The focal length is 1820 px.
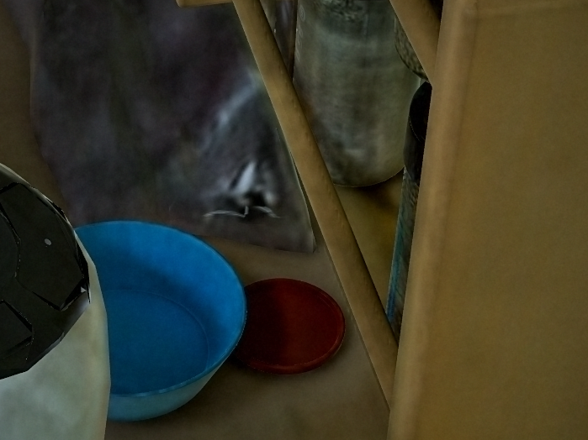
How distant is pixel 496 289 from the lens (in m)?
0.477

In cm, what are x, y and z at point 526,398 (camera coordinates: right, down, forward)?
(6.5, 5.0, 51.3)

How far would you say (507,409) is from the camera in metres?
0.515

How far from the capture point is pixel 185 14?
3.292 ft

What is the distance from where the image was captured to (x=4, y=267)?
403 mm

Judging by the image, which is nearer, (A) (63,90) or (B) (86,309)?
(B) (86,309)

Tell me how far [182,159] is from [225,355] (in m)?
0.152

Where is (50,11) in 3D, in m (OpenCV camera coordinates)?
(-0.138, -0.118, 1.027)

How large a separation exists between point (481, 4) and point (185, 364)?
0.493 metres

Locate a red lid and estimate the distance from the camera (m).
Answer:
(290, 337), 0.895 m

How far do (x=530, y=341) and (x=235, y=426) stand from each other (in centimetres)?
37.8

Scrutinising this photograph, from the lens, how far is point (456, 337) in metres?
0.486

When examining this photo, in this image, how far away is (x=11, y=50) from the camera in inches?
41.29

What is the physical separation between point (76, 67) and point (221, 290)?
177 millimetres

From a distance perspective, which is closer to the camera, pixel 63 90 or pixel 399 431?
pixel 399 431

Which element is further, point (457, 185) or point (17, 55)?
point (17, 55)

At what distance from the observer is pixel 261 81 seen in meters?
0.976

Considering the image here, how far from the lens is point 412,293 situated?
484 mm
